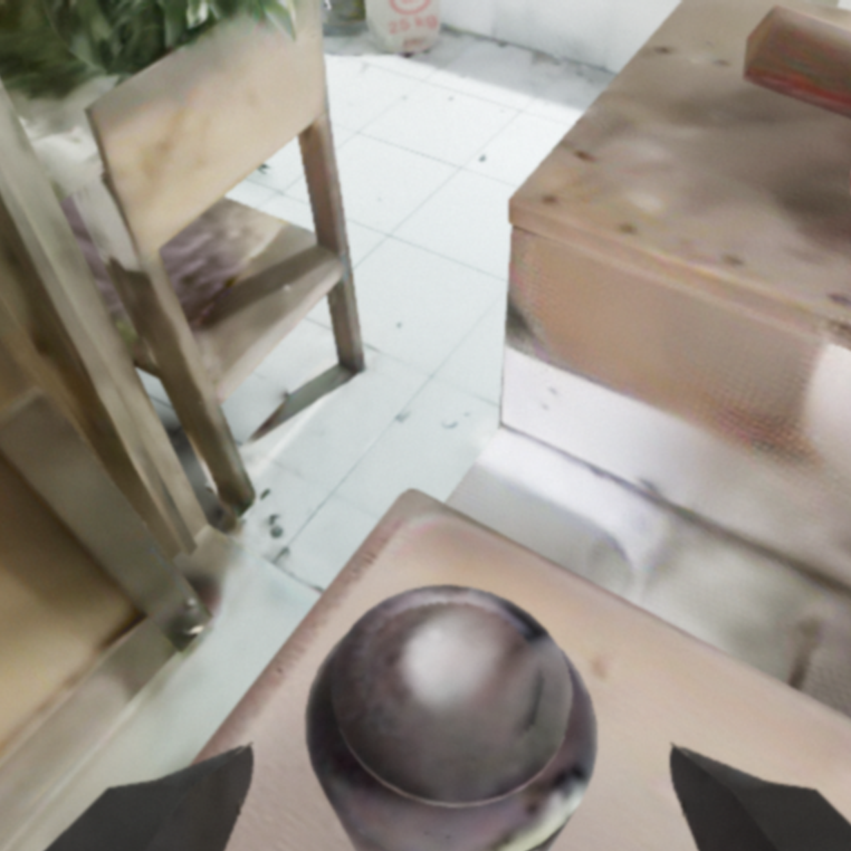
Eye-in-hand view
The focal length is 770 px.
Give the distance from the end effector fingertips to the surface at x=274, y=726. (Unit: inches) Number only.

2.9

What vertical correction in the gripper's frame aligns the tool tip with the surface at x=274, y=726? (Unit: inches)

0.7 down

